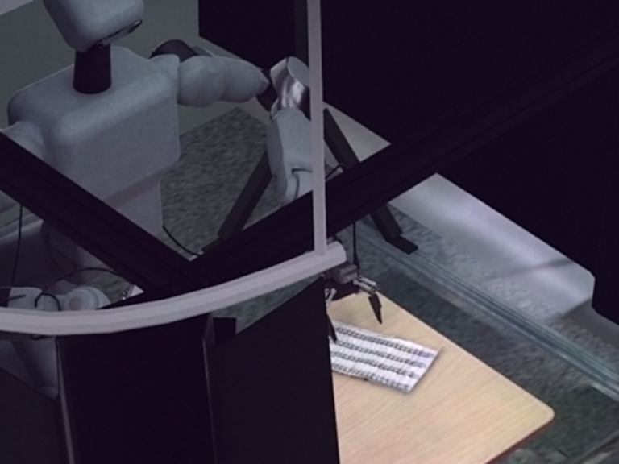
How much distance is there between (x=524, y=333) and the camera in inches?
213.86

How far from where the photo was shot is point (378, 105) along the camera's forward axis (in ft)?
19.398

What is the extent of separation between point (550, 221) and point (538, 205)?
0.050 m

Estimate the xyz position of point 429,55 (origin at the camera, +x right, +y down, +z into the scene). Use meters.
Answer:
(0.302, -0.447, 5.668)

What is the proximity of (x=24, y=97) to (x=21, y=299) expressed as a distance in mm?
445

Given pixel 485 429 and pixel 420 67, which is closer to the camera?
pixel 485 429

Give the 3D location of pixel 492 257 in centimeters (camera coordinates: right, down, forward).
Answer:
(46.4, 6.4, 569.8)

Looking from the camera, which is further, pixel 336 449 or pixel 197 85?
pixel 197 85

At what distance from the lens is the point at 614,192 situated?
5279mm

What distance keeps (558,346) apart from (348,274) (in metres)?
1.145

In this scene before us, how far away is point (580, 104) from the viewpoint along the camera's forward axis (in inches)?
209.95

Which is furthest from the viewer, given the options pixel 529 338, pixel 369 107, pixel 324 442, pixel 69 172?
pixel 369 107

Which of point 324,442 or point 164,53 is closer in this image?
point 324,442

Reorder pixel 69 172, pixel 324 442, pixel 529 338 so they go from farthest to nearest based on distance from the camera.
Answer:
pixel 529 338, pixel 69 172, pixel 324 442

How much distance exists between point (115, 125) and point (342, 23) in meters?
1.769

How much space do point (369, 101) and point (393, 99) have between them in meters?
0.108

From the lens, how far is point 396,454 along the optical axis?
422.1cm

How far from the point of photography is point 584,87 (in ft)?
17.400

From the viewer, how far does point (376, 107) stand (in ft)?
19.424

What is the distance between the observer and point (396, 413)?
14.149 ft

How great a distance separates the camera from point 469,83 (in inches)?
219.52

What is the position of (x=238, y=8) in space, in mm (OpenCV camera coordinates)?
(-198, -620, 6218)

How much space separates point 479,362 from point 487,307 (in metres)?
1.077
